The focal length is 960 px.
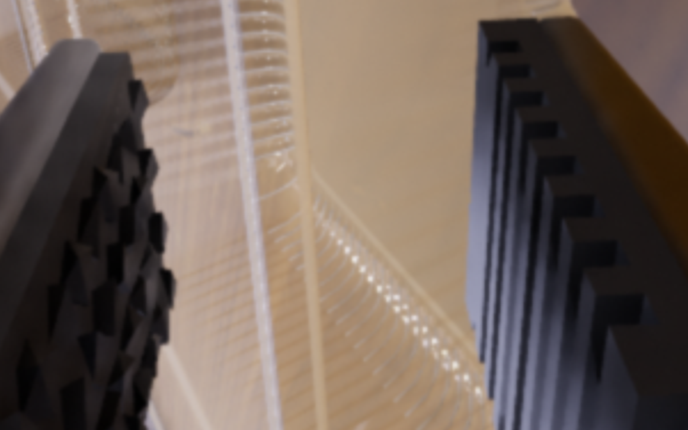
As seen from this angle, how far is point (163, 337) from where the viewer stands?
0.071 meters

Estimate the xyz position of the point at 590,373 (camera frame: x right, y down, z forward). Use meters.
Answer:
(0.011, 0.007, 0.041)

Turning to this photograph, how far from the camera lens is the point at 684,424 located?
0.115 feet

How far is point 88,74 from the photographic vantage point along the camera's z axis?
63 millimetres

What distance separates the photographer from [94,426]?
0.053 m

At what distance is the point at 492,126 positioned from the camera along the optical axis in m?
0.063

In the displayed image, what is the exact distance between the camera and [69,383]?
0.048 m

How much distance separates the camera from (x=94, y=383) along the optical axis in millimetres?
52

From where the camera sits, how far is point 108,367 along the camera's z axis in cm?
5.7

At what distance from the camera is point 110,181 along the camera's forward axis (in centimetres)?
5.5

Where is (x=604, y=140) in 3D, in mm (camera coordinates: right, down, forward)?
(14, -4, 51)

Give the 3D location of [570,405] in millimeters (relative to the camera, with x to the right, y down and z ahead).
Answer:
(10, 9, 44)
